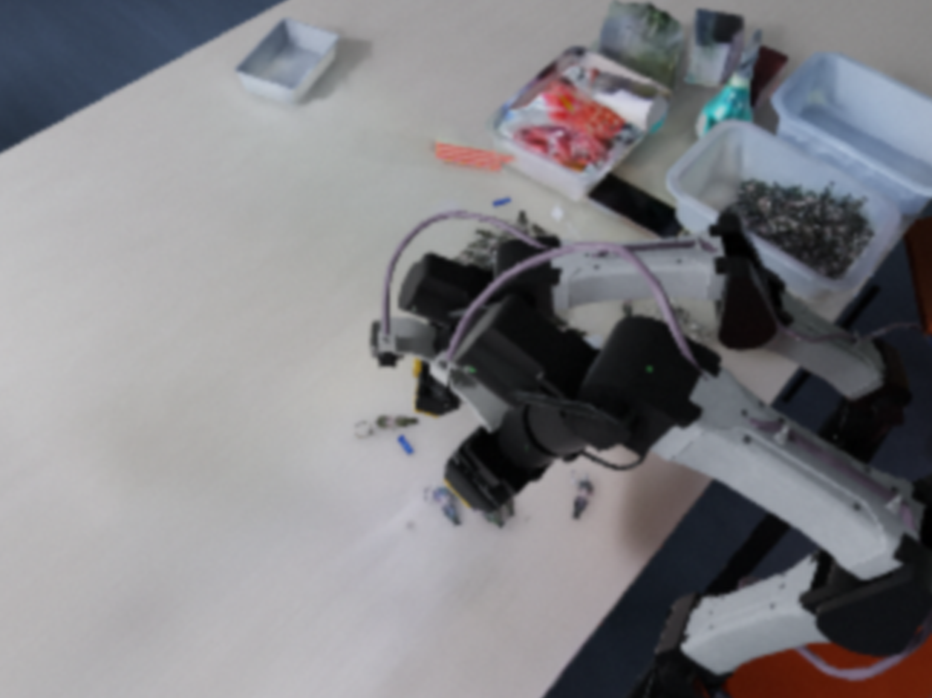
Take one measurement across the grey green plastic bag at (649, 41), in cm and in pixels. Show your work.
Actual span ≈ 15.6 cm
Edge pixels: (604, 17), (680, 58)
Span in the image = √((680 − 604)² + (58 − 17)²) = 86 px
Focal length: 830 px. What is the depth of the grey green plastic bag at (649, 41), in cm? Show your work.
Distance = focal length × actual span / span in the image = 830 × 15.6 / 86 = 150.6 cm
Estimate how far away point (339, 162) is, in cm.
137.2
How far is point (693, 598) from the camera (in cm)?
83.8
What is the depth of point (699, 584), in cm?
183.4
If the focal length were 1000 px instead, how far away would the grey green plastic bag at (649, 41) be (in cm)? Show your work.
Distance = focal length × actual span / span in the image = 1000 × 15.6 / 86 = 181.4 cm
